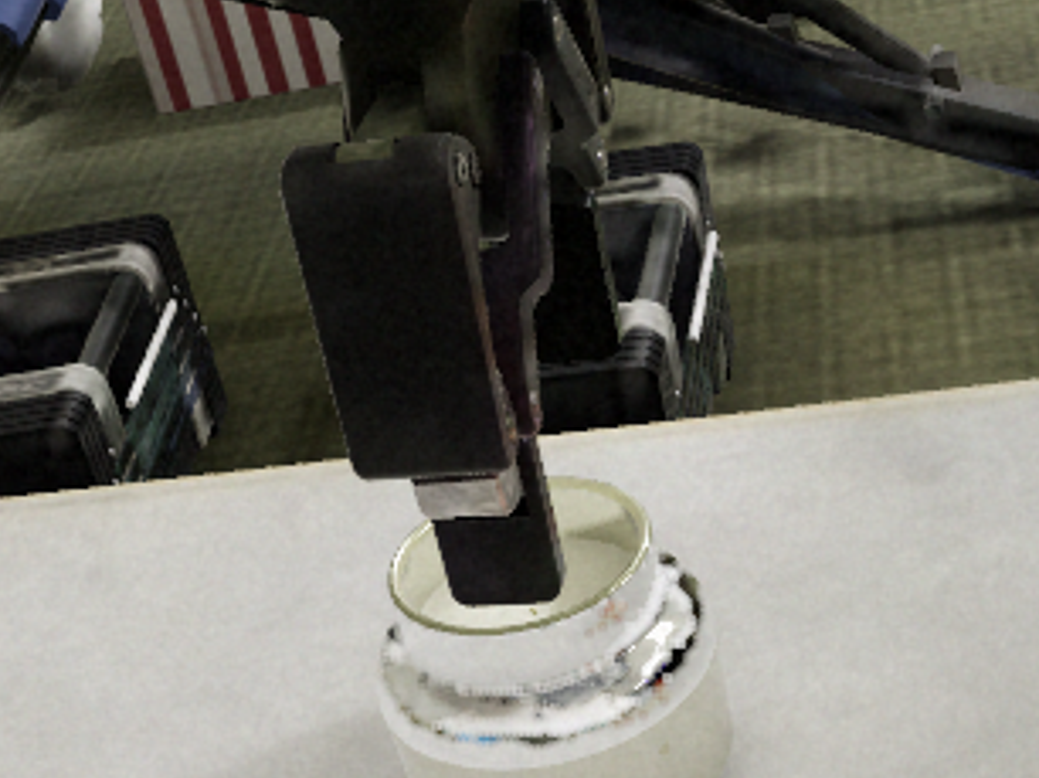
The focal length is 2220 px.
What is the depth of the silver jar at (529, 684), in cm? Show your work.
Physical size: about 7.8 cm
Endpoints: (390, 735), (716, 617)
Size in pixels = sqrt((716 - 390)^2 + (735 - 617)^2) = 347 px
Distance = focal length * physical size / size in pixels = 2220 * 7.8 / 347 = 49.9 cm
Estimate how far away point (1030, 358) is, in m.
1.501
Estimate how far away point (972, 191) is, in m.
1.722
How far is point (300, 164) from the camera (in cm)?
35.0
